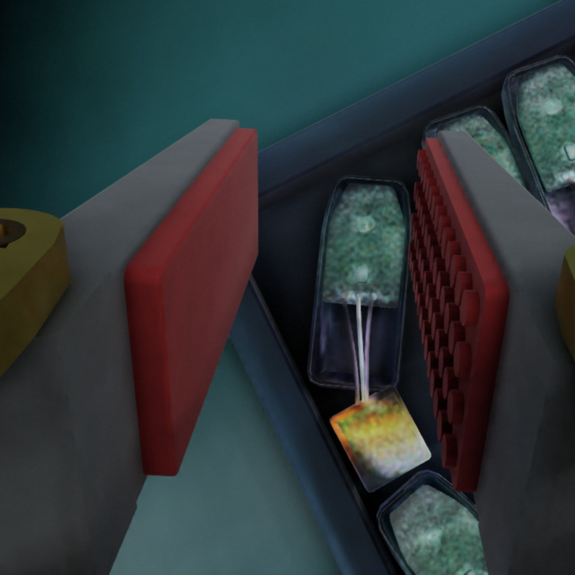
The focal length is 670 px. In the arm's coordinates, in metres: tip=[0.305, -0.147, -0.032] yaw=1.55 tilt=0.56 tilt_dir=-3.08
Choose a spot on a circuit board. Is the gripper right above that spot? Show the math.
Circuit board: pixel (353, 236)
Going straight down, the gripper lands at: (344, 246)
Gap right in the picture ≈ 0.002 m
Gap up in the picture ≈ 0.003 m
Picture right, in the arm's axes = (cos(yaw), sin(yaw)) = (cos(1.55), sin(1.55)) = (0.021, 1.000)
Picture up, in the arm's axes = (-sin(yaw), cos(yaw)) = (-1.000, 0.021)
Move = gap right × picture right + gap up × picture up = 0.002 × (0.021, 1.000) + 0.003 × (-1.000, 0.021) = (-0.003, 0.002) m
Target = tip + move = (0.305, -0.147) + (-0.003, 0.002) = (0.302, -0.145) m
Length of the move = √((-0.003)² + 0.002²) = 0.004 m
Lined up (within 0.02 m)? 0.004 < 0.02, so yes
